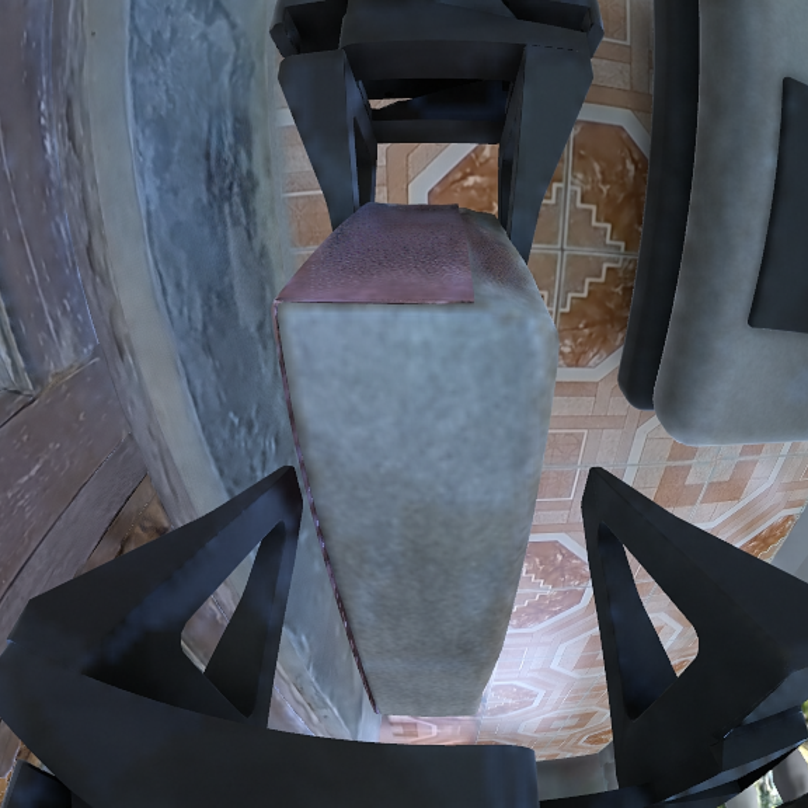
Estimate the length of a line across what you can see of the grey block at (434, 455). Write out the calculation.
Actual size ≈ 4.6 cm
Opposite edges: (303, 478), (546, 437)
Size in pixels = √((546 − 303)² + (478 − 437)²) = 246 px
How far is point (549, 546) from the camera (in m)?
0.702
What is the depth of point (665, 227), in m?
0.346
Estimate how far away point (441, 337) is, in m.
0.068
